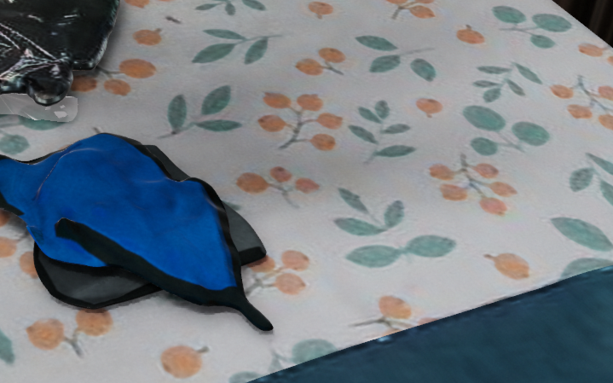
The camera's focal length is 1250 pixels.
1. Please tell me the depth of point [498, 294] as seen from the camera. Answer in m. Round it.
Approx. 0.81 m.
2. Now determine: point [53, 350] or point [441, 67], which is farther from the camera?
Point [441, 67].
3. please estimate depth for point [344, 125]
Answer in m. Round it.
Approx. 0.95 m.
